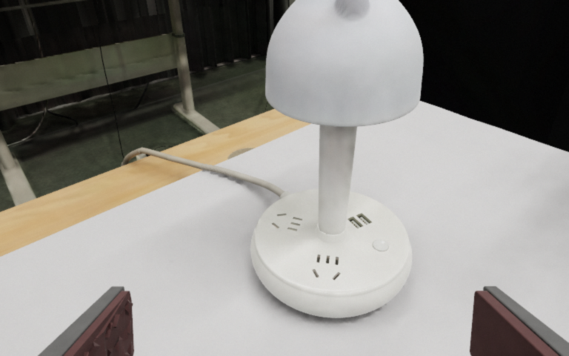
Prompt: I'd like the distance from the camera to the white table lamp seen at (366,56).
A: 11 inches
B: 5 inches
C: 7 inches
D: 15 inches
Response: C

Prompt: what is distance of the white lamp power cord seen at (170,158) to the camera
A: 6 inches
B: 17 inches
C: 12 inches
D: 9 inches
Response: B

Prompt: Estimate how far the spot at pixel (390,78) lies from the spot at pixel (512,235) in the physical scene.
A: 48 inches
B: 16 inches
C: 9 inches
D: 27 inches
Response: C

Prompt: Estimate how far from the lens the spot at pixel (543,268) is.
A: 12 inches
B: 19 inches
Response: A

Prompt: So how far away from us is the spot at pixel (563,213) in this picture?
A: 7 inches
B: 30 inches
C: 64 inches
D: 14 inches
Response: D

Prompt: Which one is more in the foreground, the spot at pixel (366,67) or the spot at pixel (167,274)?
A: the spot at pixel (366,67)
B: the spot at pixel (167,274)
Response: A

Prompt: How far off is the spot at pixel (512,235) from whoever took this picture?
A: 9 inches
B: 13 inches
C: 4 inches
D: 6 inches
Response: B

